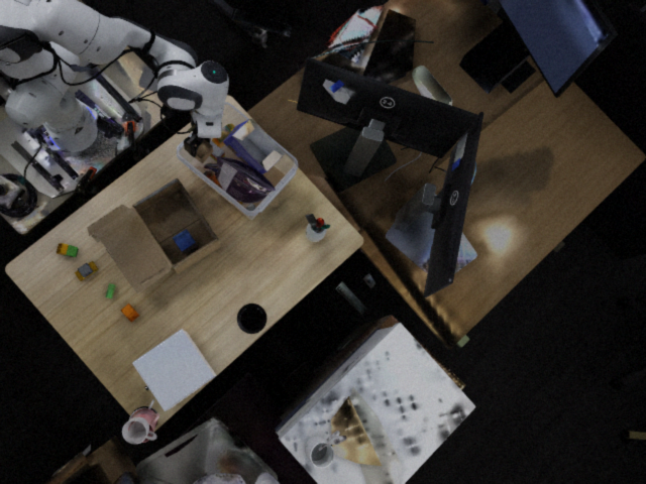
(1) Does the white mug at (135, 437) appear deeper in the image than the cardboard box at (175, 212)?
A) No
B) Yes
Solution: A
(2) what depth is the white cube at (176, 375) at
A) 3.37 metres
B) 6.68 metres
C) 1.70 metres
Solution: C
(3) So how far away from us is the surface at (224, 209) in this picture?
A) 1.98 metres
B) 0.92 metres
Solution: A
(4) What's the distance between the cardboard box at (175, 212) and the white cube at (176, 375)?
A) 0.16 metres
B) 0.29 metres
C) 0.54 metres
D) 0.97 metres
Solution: C
